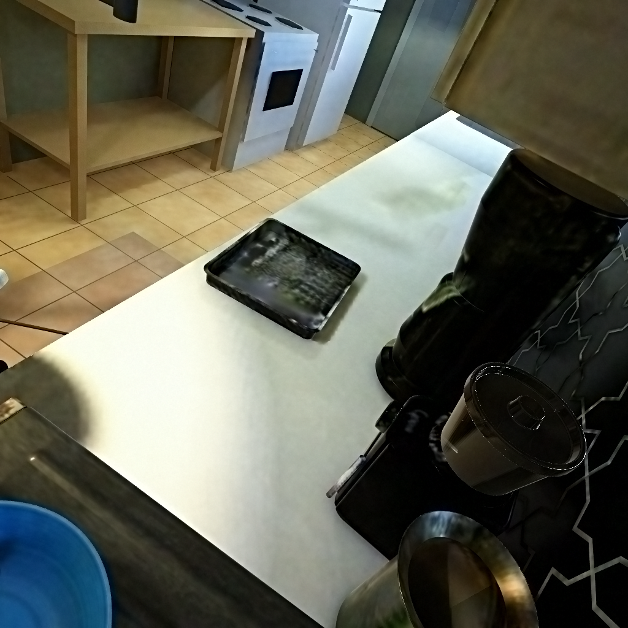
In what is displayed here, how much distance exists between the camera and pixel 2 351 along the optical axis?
1.594 meters

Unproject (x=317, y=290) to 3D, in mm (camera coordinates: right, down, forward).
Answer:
(7, -49, 914)

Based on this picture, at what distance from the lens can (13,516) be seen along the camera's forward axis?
20.9 cm

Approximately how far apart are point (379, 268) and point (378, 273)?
2.0 cm

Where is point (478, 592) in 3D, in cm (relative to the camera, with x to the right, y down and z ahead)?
(15.8, 26.9, 42.4)

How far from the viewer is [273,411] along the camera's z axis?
2.164 feet

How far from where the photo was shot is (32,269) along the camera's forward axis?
192.0 cm

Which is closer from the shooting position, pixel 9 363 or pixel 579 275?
pixel 579 275

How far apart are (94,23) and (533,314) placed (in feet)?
6.406

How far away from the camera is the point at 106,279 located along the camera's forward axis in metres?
2.022

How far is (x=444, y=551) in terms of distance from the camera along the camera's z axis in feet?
1.434

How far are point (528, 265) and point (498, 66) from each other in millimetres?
234

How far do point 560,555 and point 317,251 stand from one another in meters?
0.727

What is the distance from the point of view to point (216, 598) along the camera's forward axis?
241 mm

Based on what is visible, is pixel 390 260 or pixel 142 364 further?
pixel 390 260

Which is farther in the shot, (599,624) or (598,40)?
(598,40)

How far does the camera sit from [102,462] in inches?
10.83
